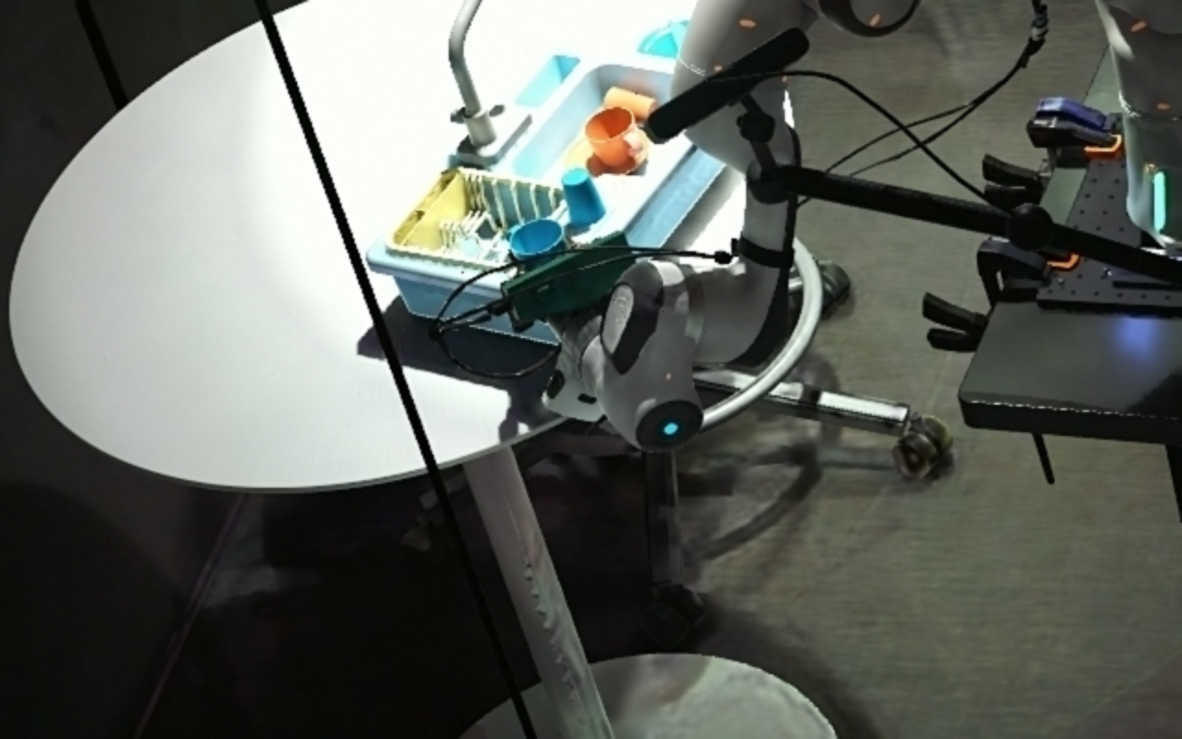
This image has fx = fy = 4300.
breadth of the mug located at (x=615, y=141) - 0.05m
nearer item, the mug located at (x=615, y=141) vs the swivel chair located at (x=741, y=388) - the mug
